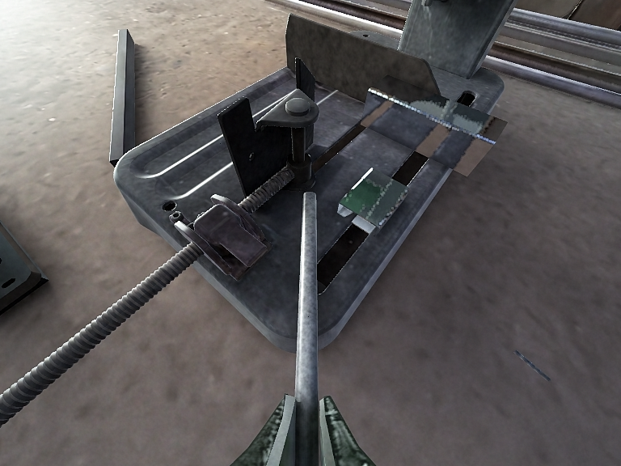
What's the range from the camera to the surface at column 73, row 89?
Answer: 41 cm
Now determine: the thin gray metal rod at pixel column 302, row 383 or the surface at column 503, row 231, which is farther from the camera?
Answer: the surface at column 503, row 231
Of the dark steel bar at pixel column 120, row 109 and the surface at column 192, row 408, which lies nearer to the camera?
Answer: the surface at column 192, row 408
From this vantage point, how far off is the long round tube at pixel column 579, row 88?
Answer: 42 cm
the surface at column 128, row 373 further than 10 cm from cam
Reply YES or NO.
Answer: YES
